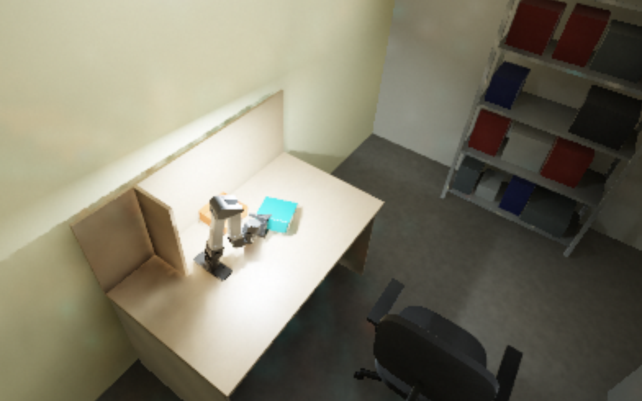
**Question:** What is the Euclidean distance between the spot at (x=331, y=261) and the teal bin @ (x=279, y=218), in metres? Return JSON.
**Answer:** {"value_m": 0.34}

**Question:** Depth reading at the teal bin @ (x=279, y=218), in metres? Return JSON.
**Answer:** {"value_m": 2.18}

**Question:** Looking at this photo, what's the depth of the spot at (x=524, y=354), in metres? Return JSON.
**Answer:** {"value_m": 2.64}

**Question:** Distance of the spot at (x=243, y=171) from the lens, in metres? Return JSON.
**Answer:** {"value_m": 2.41}

**Question:** whats closer to the camera the spot at (x=107, y=310) or the spot at (x=293, y=69)
Return JSON.
**Answer:** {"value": "spot at (x=107, y=310)"}

**Question:** Between the spot at (x=107, y=310) and the spot at (x=524, y=354), what's the distance, in metres? Return JSON.
**Answer:** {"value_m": 2.37}

